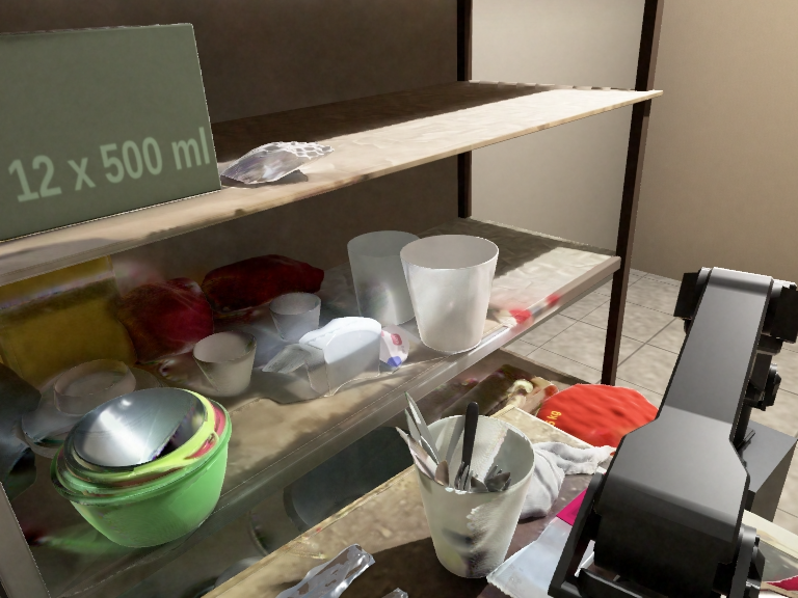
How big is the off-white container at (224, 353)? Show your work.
Actual size ~ 12.1 cm
Opposite edges: (223, 332), (223, 394)
Size in pixels = 394 - 332 = 62 px
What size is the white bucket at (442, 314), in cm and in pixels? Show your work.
Actual size ~ 24.9 cm
Opposite edges: (449, 234), (449, 351)
Size in pixels = 351 - 234 = 117 px
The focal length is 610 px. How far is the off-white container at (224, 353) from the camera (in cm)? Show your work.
Distance = focal length * actual size / size in pixels = 610 * 12.1 / 62 = 119.0 cm
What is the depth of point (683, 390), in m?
0.345
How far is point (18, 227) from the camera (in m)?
0.654
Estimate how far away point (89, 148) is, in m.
0.677
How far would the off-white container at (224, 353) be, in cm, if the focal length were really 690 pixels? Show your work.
Distance = focal length * actual size / size in pixels = 690 * 12.1 / 62 = 134.7 cm
